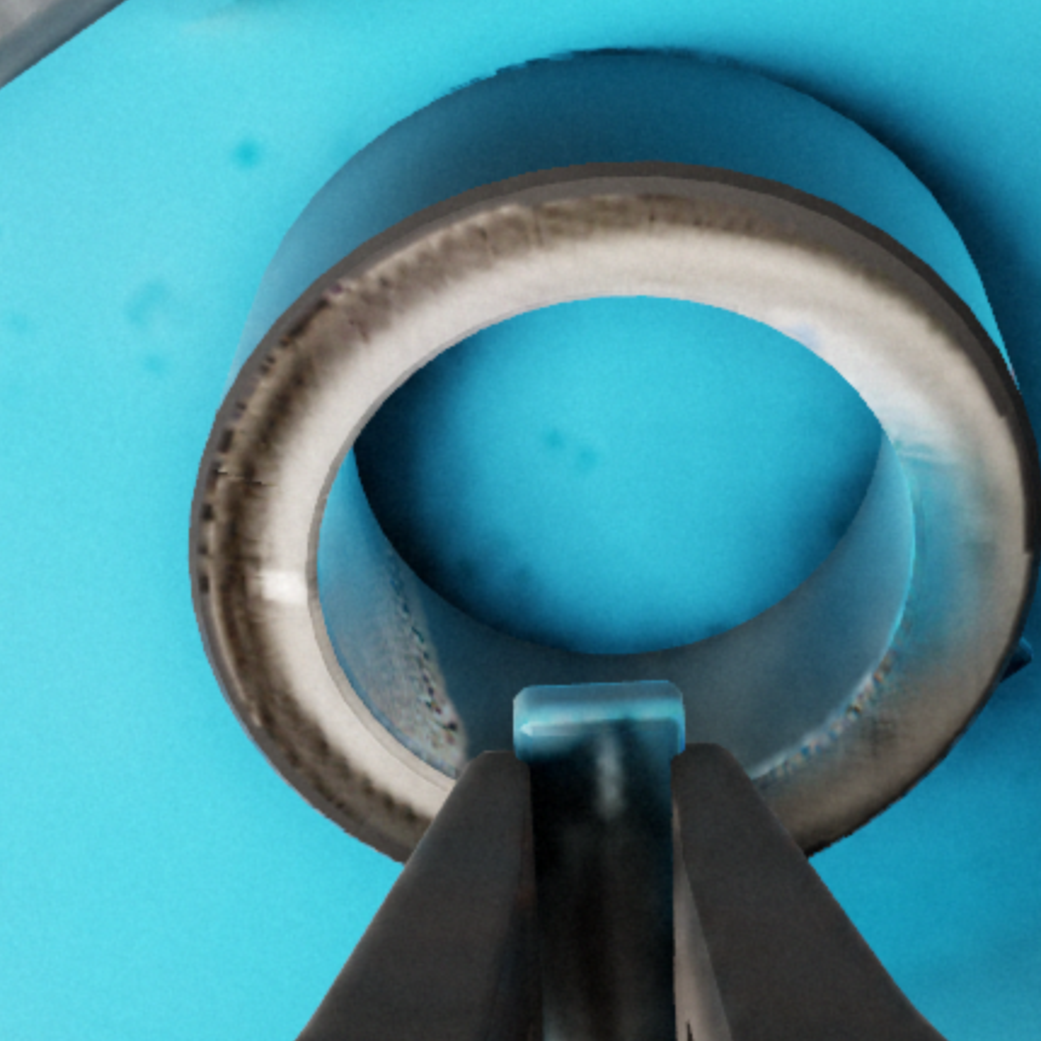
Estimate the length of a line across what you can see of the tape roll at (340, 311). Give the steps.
Actual span ≈ 4.8 cm
Opposite edges: (198, 466), (1038, 451)
Span in pixels = √((1038 - 198)² + (466 - 451)²) = 840 px
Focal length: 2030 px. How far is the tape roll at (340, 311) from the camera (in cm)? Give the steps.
Distance from the camera = focal length × actual span / span in pixels = 2030 × 4.8 / 840 = 11.6 cm
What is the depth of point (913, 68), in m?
0.127
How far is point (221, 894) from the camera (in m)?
0.159
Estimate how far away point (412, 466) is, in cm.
14.0
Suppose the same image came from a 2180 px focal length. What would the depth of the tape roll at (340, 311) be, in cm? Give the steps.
Distance from the camera = focal length × actual span / span in pixels = 2180 × 4.8 / 840 = 12.5 cm
